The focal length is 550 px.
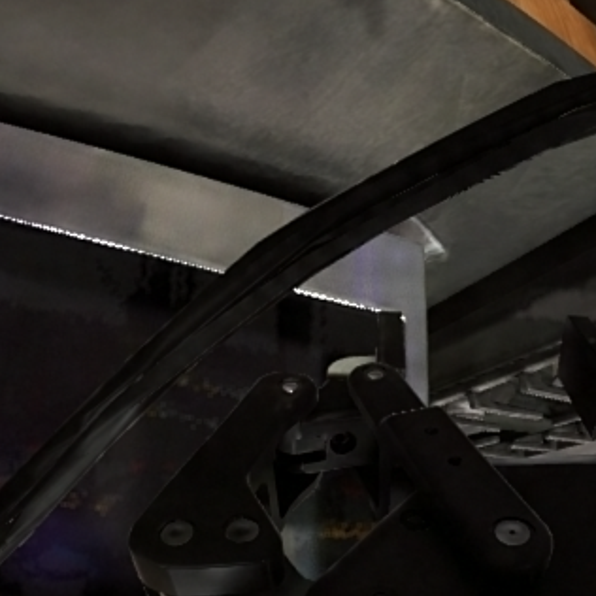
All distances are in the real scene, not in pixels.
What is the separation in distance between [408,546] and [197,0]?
24.3 centimetres

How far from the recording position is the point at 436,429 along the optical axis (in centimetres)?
9.3

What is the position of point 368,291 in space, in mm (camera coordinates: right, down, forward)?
(42, -4, 327)

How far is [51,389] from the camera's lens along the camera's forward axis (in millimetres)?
239

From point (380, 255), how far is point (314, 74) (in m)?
0.122

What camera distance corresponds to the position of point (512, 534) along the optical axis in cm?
6.7

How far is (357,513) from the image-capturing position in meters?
0.271

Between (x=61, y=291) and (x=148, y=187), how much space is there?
7.7cm

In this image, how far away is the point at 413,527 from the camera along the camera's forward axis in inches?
3.06

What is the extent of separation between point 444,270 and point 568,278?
0.356ft

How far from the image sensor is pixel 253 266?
0.074 meters

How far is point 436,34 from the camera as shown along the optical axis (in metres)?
0.237

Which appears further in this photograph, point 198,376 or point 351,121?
point 351,121

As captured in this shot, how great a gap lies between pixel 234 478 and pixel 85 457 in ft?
0.081

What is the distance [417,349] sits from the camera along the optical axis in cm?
32.4

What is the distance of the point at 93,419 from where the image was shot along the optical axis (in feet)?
0.275

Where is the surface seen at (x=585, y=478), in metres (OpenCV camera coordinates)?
(0.049, 0.032, 0.084)

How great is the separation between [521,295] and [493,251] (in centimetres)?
4.1

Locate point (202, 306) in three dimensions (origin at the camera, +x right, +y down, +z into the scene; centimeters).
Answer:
(-1.3, 0.1, 7.7)
